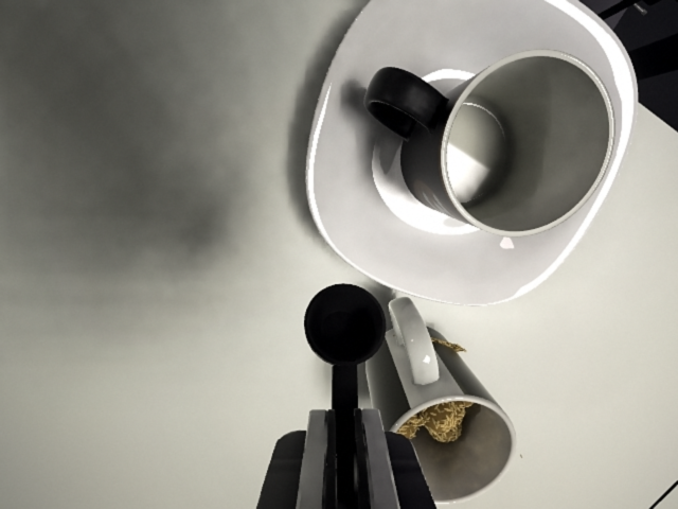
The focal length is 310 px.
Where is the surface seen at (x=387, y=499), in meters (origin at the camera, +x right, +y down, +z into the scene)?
(0.008, 0.039, 0.050)

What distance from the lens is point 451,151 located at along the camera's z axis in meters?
0.235

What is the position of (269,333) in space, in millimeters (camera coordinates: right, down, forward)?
(-62, 70, 279)

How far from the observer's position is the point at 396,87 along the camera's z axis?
15.6 centimetres

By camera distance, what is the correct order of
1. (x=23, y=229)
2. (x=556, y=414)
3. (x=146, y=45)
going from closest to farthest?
(x=146, y=45) < (x=23, y=229) < (x=556, y=414)

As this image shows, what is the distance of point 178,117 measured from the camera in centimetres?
22.9

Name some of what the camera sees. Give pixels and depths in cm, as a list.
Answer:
- mug (550, 132): 19.6 cm

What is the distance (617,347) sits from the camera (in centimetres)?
30.4

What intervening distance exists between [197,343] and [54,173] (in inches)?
6.67

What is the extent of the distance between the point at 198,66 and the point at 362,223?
160 millimetres

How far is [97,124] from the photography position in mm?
228

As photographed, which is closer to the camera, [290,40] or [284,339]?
[290,40]

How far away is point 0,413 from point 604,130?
1.654 feet

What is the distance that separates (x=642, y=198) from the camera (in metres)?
0.265

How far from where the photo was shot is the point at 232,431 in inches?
12.00

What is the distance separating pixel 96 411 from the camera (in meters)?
0.291

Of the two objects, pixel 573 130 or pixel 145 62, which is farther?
pixel 145 62

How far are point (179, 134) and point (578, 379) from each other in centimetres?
42.1
